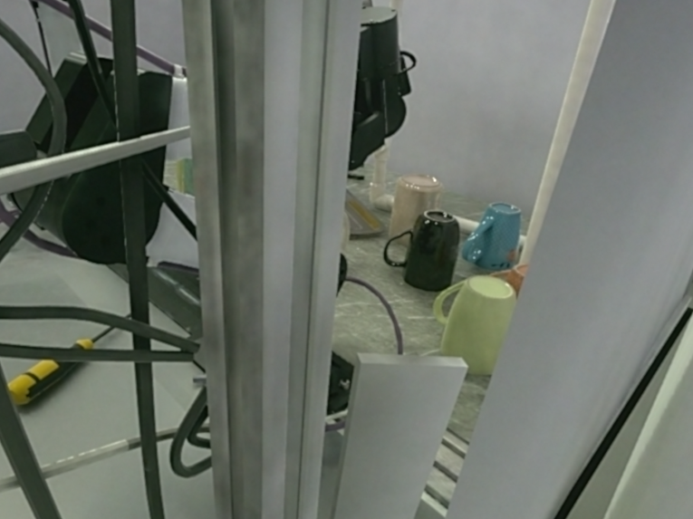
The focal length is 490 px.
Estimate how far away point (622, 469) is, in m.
1.47
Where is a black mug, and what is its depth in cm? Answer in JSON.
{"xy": [420, 261], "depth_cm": 75.5}
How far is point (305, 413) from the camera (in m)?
0.17
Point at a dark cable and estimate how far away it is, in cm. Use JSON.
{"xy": [16, 232], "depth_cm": 13.0}
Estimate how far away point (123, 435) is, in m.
0.47
